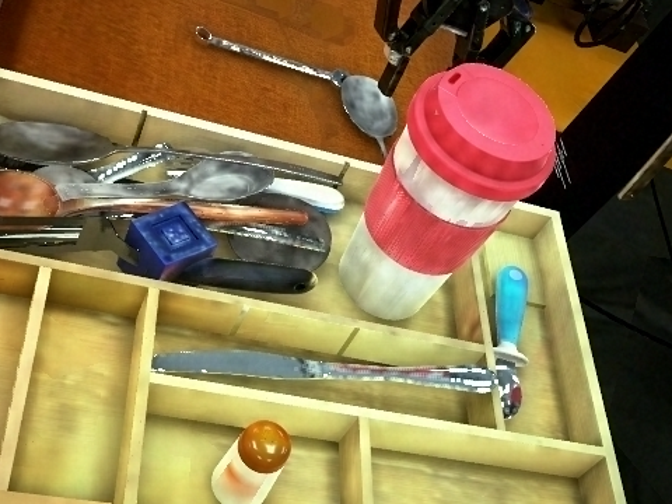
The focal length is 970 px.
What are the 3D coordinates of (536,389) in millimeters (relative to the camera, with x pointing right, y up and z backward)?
(145, -100, -695)

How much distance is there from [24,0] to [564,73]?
4.702 ft

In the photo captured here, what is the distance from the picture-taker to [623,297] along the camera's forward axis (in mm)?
1734

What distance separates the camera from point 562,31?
2.209m

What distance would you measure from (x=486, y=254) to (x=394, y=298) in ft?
0.419

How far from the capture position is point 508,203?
1.923 feet

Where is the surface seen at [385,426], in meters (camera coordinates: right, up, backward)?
(0.031, -0.107, -0.594)

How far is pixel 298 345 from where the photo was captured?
0.638 metres

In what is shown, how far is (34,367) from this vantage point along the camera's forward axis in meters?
0.564

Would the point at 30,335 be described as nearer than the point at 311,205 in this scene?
Yes

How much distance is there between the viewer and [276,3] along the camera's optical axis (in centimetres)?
105.3

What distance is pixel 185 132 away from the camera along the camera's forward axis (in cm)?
68.6

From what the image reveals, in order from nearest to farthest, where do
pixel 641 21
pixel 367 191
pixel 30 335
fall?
pixel 30 335 < pixel 367 191 < pixel 641 21

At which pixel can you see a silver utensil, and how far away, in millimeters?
(219,224), 649 millimeters

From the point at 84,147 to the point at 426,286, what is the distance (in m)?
0.251

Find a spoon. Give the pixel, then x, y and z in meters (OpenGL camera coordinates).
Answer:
[226,185], at (-0.077, 0.046, -0.680)

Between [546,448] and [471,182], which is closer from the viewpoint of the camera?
[471,182]

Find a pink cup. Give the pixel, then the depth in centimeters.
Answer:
[412, 212], 59.7 centimeters

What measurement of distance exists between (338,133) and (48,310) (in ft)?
1.457

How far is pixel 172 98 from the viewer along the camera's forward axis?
90.8 centimetres
